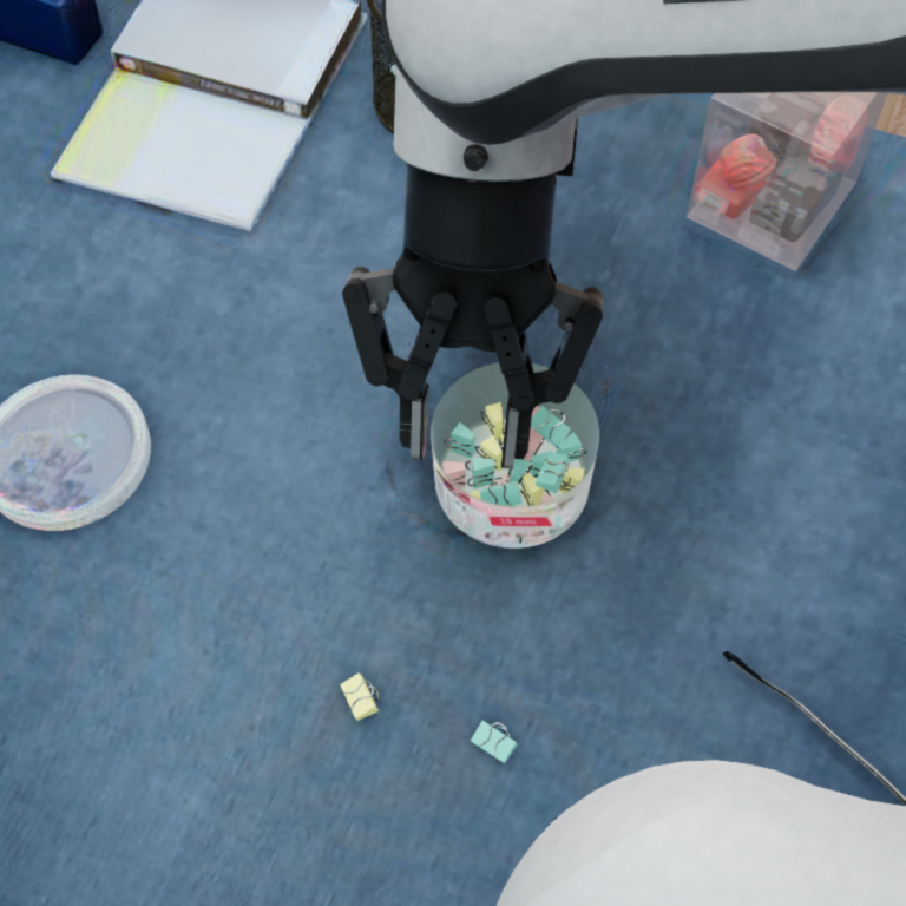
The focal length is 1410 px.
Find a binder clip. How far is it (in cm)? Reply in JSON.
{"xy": [538, 424], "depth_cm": 80.7}
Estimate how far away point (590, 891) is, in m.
0.327
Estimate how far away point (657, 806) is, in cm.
33.6
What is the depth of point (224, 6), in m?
0.997
